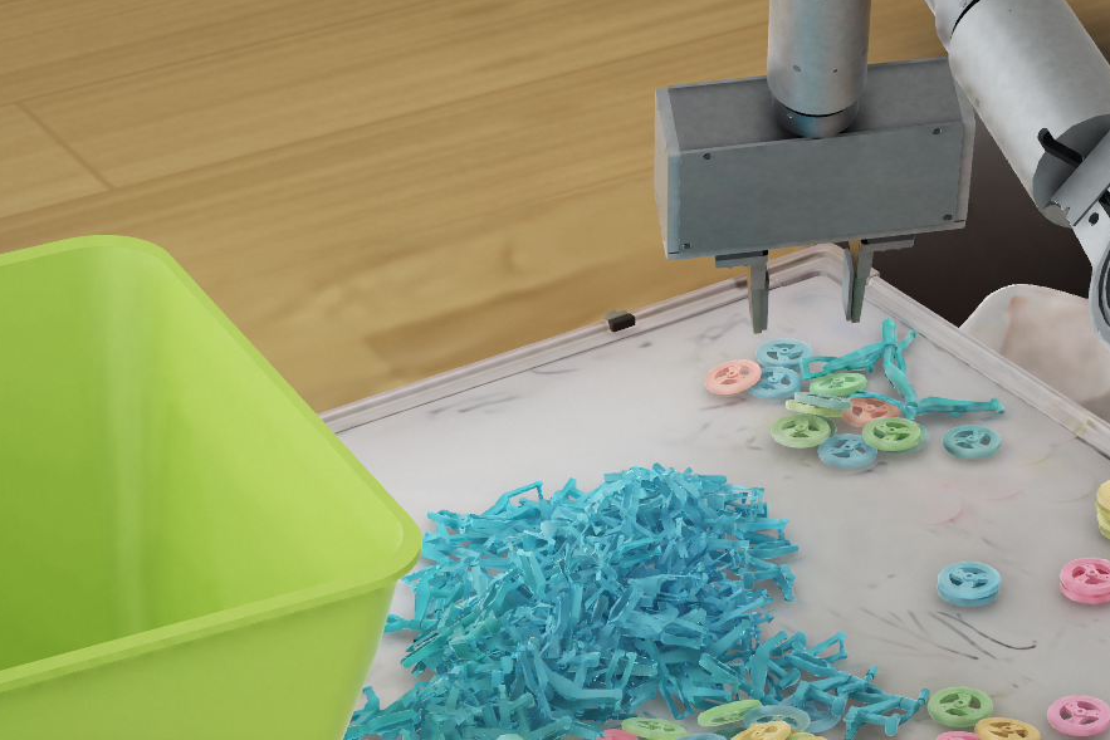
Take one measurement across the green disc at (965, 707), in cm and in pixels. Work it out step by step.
Physical size ≈ 3.0 cm
Edge pixels: (927, 707), (992, 707)
Size in pixels = 992 - 927 = 65 px
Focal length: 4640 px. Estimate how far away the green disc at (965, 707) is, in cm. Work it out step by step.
Depth = focal length · physical size / size in pixels = 4640 · 3.0 / 65 = 214.2 cm
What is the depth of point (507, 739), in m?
2.006
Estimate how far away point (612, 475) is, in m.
2.285
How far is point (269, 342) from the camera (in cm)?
349.6
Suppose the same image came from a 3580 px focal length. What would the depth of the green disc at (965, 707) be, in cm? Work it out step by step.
Depth = focal length · physical size / size in pixels = 3580 · 3.0 / 65 = 165.2 cm
